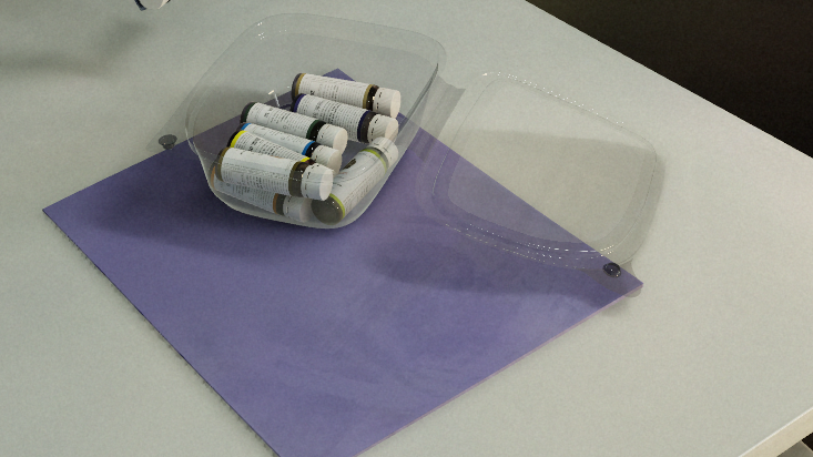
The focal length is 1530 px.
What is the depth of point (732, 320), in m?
0.93
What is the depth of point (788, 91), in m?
2.33
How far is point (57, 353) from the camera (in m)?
0.97
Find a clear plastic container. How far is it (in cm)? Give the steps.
Position in the image: (569, 203)
Endpoints: (189, 92), (664, 195)
Span in pixels = √((664 − 189)² + (195 − 92)²) = 486 px
True span ≈ 32.9 cm
Distance from the camera = focal length × true span / span in pixels = 1530 × 32.9 / 486 = 103.6 cm
